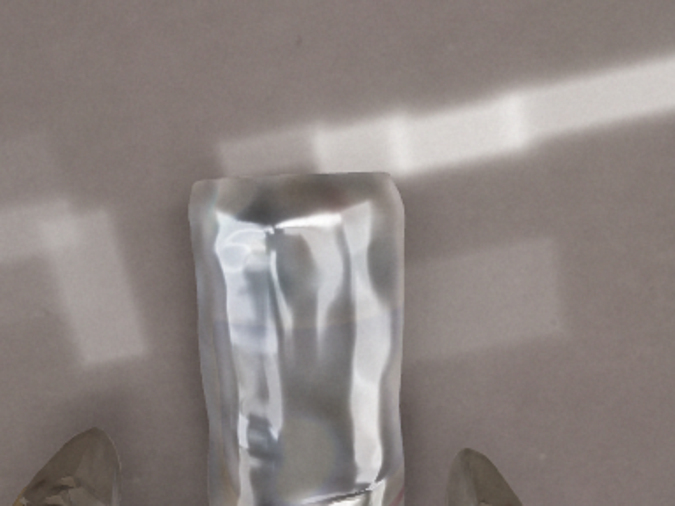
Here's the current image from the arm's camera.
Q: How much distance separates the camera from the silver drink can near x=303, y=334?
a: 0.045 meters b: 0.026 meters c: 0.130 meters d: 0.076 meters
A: d
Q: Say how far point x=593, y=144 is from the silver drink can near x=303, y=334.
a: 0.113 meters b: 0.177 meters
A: a
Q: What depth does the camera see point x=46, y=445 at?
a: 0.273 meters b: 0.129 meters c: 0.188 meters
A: b
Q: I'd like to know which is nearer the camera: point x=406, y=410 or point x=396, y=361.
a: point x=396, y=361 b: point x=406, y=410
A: a
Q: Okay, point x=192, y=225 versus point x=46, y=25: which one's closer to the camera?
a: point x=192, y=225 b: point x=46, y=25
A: a
